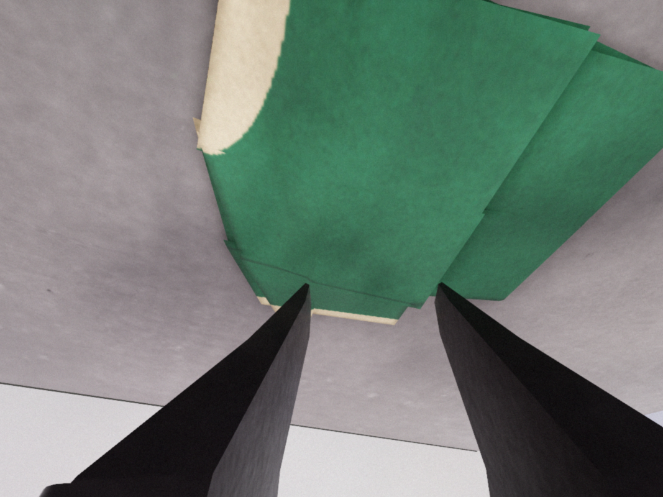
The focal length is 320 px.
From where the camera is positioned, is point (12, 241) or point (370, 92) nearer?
point (370, 92)

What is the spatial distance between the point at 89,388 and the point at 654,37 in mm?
631

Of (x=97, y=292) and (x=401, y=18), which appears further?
(x=97, y=292)

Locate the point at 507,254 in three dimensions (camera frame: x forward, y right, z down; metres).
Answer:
(0.204, 0.114, 0.004)

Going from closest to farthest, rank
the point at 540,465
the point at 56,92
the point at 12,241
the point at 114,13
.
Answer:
the point at 540,465 → the point at 114,13 → the point at 56,92 → the point at 12,241

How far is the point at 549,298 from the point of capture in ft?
0.884

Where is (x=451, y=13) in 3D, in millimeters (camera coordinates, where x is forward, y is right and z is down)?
(105, 40, -78)

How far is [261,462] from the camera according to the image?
0.075 m

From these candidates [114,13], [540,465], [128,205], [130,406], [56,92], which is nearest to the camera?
[540,465]

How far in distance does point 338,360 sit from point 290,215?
0.240m

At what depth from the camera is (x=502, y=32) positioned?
106 mm

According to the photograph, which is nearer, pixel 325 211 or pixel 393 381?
pixel 325 211

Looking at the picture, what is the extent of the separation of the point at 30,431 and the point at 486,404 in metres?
0.581

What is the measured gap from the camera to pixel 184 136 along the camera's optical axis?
0.174 meters

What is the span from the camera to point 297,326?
100 millimetres

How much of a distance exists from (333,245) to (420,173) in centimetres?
6.7

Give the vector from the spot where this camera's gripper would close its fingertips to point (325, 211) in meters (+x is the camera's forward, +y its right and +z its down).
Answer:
(0.051, -0.018, -0.036)

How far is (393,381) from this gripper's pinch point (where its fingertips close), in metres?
0.337

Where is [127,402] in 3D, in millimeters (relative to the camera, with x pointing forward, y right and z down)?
(491, -299, 228)

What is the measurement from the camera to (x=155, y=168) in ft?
0.619

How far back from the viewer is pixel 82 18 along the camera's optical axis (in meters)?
0.137

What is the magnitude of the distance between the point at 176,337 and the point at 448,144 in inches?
12.65

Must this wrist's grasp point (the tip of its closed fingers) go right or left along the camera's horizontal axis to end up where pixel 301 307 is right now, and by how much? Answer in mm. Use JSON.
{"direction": "left", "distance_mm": 25}

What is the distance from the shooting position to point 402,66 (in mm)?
119

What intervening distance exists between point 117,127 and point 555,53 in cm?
19.7

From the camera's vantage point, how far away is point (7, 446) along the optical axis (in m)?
0.415

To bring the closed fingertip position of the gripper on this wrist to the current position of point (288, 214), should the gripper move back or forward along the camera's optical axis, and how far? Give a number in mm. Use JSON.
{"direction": "forward", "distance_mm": 60}
